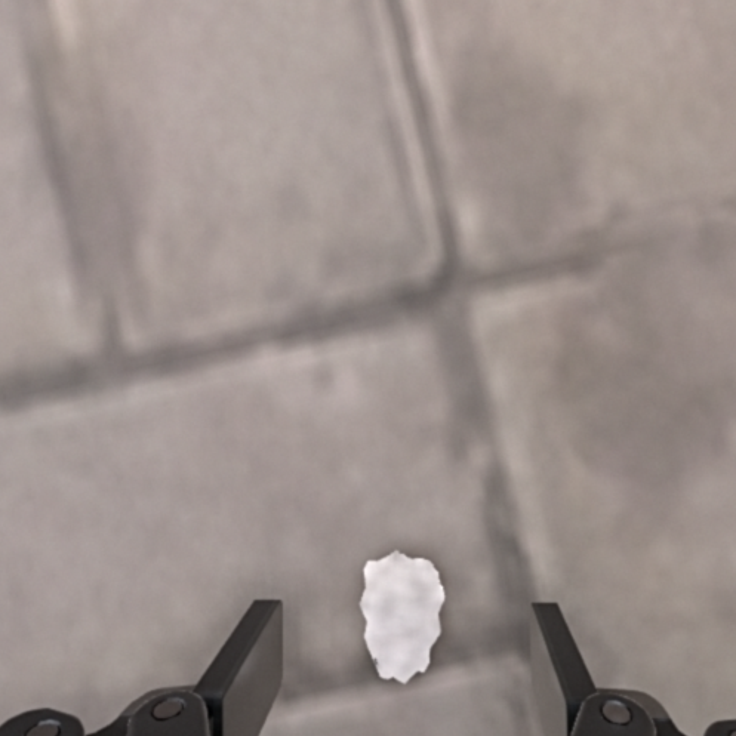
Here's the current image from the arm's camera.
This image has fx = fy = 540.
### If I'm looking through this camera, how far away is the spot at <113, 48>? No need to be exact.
about 0.16 metres

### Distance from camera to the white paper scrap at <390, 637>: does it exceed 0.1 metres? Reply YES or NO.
YES

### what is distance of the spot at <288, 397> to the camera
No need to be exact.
about 0.16 metres

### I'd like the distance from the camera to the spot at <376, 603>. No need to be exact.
about 0.16 metres

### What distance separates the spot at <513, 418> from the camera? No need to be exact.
about 0.15 metres

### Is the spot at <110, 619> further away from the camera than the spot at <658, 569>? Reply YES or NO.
YES

